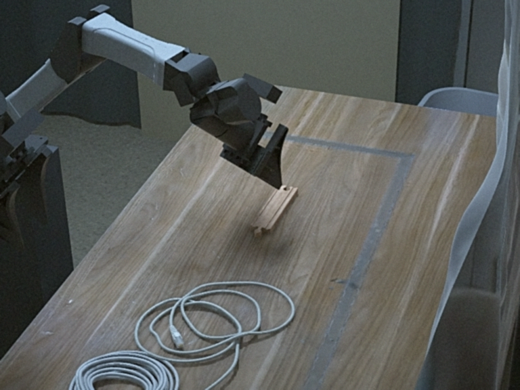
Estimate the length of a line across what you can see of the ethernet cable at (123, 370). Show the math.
Actual size: about 13.8 cm
Edges: (77, 370), (167, 370)
Size in the image = 167 - 77 = 90 px
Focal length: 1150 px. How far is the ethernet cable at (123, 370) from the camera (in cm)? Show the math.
Distance = focal length * actual size / size in the image = 1150 * 13.8 / 90 = 176.3 cm
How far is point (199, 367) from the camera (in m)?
1.761
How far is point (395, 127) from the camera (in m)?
2.395
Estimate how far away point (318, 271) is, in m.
1.969
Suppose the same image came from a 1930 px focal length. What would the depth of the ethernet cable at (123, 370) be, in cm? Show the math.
Distance = focal length * actual size / size in the image = 1930 * 13.8 / 90 = 295.9 cm
